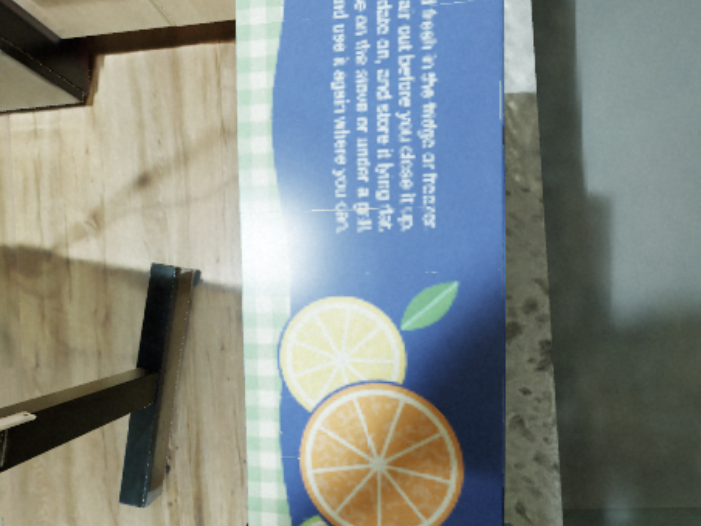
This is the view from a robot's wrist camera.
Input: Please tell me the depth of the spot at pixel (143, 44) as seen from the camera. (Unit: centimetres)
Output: 116.8 cm.
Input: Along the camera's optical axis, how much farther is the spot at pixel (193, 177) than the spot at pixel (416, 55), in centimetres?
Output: 102.9 cm.
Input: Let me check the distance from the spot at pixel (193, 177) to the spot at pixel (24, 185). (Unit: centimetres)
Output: 49.0 cm.
